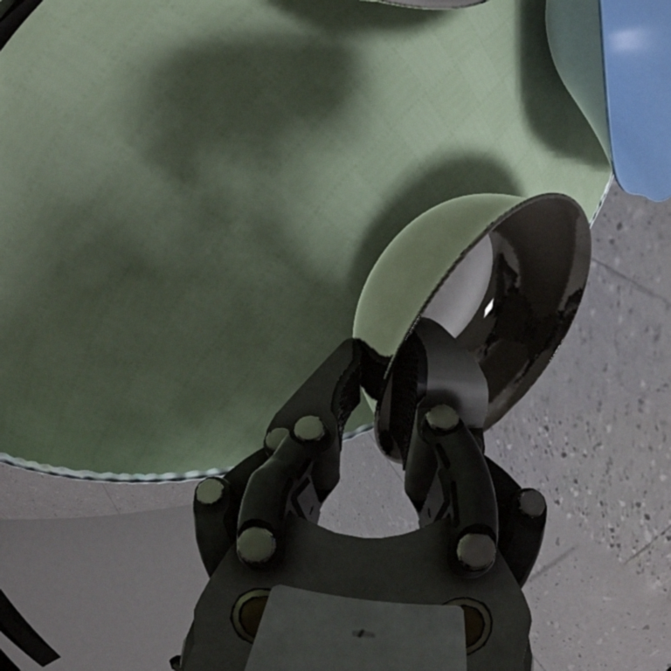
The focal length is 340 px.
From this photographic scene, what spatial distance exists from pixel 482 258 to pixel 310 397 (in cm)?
11.9

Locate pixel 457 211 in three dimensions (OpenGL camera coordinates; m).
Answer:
(0.038, 0.039, -0.097)

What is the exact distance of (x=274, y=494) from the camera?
0.064 meters

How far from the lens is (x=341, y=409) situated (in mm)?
105

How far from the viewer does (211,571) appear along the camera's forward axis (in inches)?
2.42

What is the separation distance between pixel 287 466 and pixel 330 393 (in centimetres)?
3.3

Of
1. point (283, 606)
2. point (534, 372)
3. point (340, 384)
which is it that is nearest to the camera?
point (283, 606)

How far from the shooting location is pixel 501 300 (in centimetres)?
17.5

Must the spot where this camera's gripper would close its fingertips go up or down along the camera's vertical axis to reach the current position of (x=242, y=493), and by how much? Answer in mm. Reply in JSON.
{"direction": "down", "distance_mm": 40}

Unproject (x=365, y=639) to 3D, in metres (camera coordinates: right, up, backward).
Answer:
(0.006, -0.057, -0.045)

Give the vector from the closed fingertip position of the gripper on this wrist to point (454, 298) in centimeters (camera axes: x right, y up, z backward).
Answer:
(4.8, 2.3, -4.1)

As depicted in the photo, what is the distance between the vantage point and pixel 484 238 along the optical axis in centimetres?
15.2

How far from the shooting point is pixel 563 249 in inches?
5.06

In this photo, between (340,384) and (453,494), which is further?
(340,384)

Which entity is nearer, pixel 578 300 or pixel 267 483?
pixel 267 483

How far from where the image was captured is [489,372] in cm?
17.8

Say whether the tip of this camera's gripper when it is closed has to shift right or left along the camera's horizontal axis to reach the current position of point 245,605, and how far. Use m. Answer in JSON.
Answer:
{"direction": "left", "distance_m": 0.034}

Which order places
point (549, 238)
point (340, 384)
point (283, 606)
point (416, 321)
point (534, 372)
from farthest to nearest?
point (534, 372) > point (549, 238) > point (340, 384) > point (416, 321) > point (283, 606)

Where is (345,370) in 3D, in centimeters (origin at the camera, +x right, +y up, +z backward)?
(0.3, -1.1, -10.9)

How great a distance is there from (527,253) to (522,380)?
6.9 cm

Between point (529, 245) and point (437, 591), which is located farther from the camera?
point (529, 245)

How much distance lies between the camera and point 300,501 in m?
0.072

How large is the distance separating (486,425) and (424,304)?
117 mm

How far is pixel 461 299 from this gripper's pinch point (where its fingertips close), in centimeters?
7.2

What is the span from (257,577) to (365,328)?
8.0 centimetres

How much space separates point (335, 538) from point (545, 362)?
15.5cm

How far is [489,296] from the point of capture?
17.6cm
